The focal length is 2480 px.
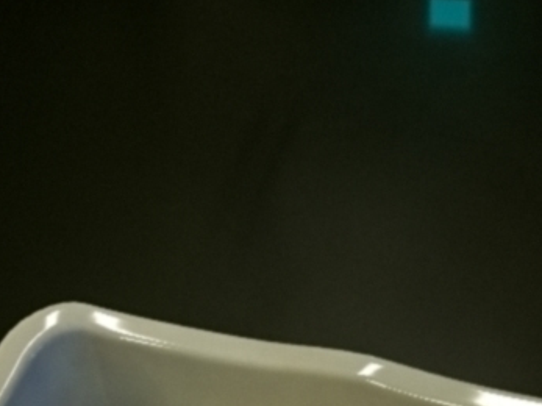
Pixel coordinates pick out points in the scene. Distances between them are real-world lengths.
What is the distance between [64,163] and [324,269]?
5.42 inches

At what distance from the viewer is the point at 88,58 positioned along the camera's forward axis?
1.190m

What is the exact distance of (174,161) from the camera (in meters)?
1.131

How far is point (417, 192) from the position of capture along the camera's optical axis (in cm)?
111.3

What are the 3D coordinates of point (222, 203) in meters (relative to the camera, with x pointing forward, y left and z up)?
(1.109, 0.022, 0.000)

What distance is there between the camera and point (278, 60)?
46.74 inches

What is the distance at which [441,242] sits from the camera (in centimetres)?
108.8

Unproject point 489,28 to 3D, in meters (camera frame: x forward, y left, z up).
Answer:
(1.204, -0.106, 0.084)

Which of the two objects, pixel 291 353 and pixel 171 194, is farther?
pixel 171 194

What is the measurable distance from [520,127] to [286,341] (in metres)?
0.178

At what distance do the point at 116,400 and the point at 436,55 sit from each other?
333 millimetres

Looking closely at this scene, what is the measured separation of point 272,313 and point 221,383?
6.26 inches

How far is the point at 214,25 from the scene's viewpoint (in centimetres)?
120.8

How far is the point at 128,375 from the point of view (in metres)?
0.910

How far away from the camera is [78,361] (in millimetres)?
907

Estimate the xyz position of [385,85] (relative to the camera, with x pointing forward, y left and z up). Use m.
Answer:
(1.172, -0.054, 0.056)

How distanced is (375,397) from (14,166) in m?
0.307

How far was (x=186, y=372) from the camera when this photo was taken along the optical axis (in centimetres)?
90.0

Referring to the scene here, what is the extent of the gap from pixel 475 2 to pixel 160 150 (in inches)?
7.42
